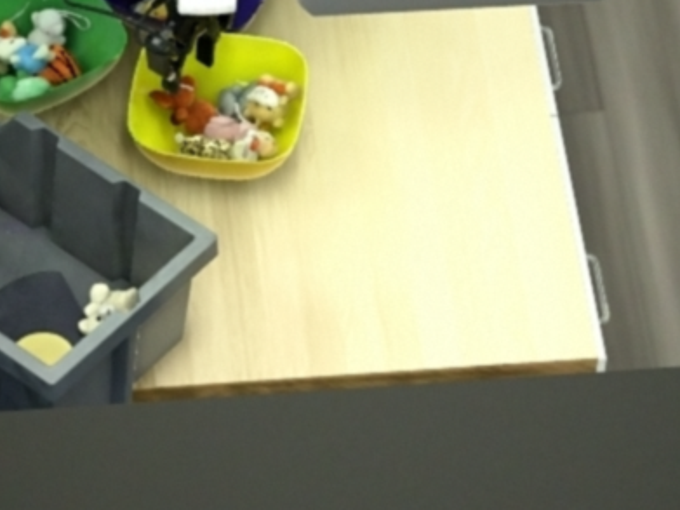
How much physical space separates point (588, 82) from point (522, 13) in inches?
45.11

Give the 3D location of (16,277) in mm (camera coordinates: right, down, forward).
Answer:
(-360, 25, 4383)

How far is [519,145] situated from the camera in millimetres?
4557

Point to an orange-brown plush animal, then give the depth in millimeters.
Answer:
[197,108], 4521 millimeters

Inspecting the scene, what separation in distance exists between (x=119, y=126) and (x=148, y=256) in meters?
0.295

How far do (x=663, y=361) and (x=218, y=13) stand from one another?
4.566 ft

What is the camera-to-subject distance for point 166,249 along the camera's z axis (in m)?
4.276

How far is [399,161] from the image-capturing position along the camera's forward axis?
453.5 centimetres

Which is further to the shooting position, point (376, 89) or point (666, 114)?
point (666, 114)

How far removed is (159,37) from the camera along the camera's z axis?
13.965 feet

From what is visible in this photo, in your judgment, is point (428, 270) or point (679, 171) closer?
point (428, 270)

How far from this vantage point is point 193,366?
4.328 m

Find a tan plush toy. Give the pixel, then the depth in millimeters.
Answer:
[268, 114], 4503 millimeters

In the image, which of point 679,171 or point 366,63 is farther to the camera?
point 679,171

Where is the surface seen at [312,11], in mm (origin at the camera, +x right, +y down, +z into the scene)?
(-18, -159, 2567)

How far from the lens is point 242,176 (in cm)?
445.5

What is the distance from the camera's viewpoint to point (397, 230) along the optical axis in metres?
4.466

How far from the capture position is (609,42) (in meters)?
5.886

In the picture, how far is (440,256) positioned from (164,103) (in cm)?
36.8
